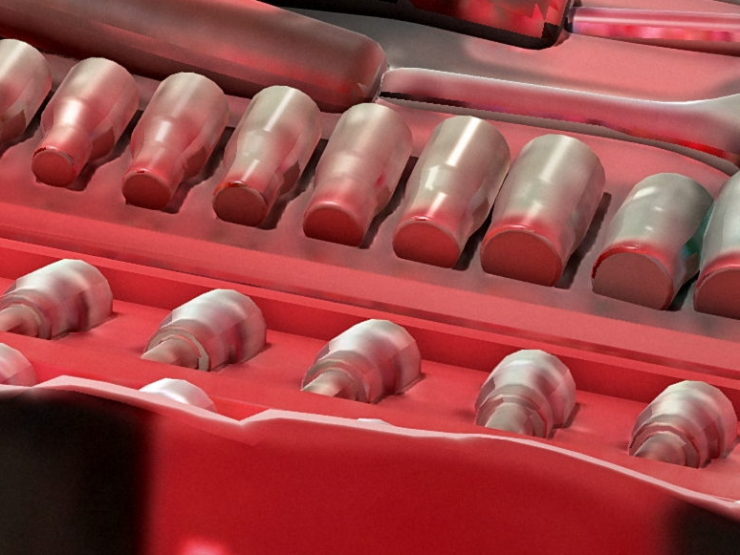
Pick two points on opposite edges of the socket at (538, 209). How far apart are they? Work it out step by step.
Actual span ≈ 1.3 cm
Edge pixels: (499, 192), (586, 230)
Apparent span = √((586 − 499)² + (230 − 192)²) = 95 px
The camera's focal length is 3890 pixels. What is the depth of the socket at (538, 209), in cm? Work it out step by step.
Distance from the camera = focal length × actual span ÷ apparent span = 3890 × 1.3 ÷ 95 = 53.2 cm
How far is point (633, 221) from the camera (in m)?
0.545
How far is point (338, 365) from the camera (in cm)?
48.9
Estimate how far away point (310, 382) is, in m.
0.490
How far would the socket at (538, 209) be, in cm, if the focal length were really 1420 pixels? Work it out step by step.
Distance from the camera = focal length × actual span ÷ apparent span = 1420 × 1.3 ÷ 95 = 19.4 cm
